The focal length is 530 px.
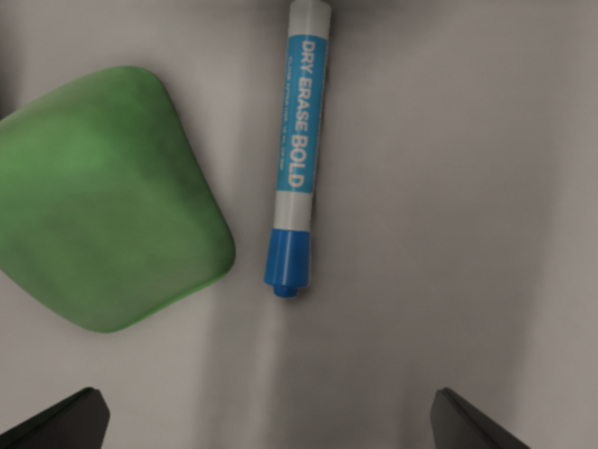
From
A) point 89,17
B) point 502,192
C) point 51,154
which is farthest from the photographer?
point 89,17

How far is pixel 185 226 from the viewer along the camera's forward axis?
8.26 inches

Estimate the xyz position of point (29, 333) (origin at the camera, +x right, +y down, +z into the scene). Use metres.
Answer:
(-0.127, 0.052, 0.252)

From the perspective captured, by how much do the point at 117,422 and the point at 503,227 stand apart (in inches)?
7.67

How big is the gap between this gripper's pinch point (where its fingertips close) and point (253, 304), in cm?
11.9

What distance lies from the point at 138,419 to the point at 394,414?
0.117 meters

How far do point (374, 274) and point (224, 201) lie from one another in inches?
2.90

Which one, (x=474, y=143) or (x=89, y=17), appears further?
(x=89, y=17)

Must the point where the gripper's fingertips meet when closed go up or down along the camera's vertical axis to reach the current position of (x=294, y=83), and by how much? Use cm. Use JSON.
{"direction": "up", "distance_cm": 9.6}

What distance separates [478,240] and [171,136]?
134 mm

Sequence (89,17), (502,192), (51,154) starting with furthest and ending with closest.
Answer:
(89,17) → (502,192) → (51,154)

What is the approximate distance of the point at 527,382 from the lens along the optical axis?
0.222m

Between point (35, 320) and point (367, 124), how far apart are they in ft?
0.588

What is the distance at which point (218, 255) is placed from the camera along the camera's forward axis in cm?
22.8

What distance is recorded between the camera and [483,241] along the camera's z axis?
22.3 centimetres

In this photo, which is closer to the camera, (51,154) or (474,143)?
(51,154)

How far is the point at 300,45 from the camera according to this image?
8.42 inches

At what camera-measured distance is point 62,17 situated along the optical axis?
0.246 metres

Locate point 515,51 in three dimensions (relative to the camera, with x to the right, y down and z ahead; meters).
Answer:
(0.090, -0.072, 0.219)

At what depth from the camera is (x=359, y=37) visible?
0.228 m

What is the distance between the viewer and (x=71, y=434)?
0.337ft

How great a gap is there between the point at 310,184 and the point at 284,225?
0.065 feet

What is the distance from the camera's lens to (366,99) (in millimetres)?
228

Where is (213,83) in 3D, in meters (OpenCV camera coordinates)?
(-0.038, -0.063, 0.237)

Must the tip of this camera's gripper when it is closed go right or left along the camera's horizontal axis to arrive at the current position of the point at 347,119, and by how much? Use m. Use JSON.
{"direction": "right", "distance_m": 0.028}

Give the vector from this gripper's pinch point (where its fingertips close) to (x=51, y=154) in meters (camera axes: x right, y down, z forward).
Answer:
(-0.072, -0.062, 0.050)

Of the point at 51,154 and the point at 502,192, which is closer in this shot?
the point at 51,154
